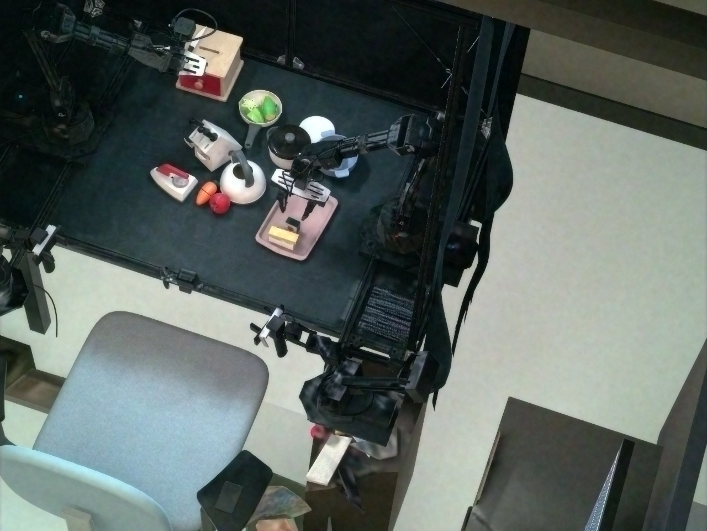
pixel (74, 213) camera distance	14 feet
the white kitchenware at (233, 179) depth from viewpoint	14 feet
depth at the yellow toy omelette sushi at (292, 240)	13 feet
